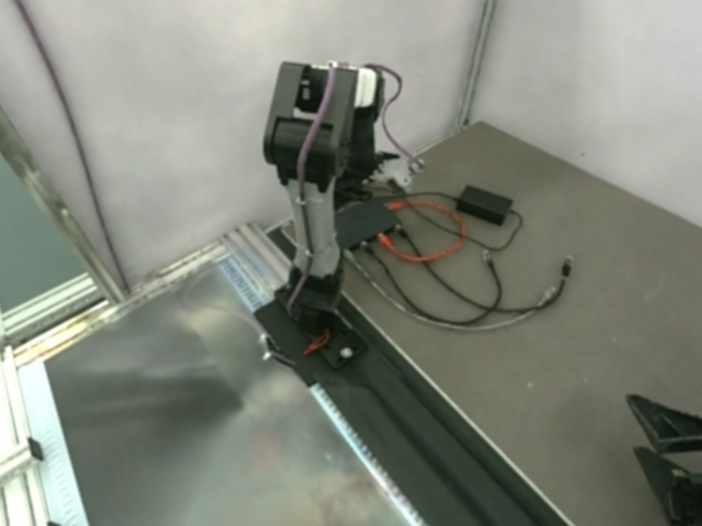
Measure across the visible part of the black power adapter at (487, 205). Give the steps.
Real size ~ 10.8 cm
Opposite edges: (459, 196), (508, 213)
Apparent size = sqrt((508 - 459)**2 + (213 - 196)**2) = 52 px
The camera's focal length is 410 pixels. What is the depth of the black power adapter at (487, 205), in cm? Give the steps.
Depth = focal length * real size / apparent size = 410 * 10.8 / 52 = 85.2 cm
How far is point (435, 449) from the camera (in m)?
0.60
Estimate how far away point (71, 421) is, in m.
0.66
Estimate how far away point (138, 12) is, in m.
0.58
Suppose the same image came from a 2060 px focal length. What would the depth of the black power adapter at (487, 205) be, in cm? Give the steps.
Depth = focal length * real size / apparent size = 2060 * 10.8 / 52 = 427.8 cm
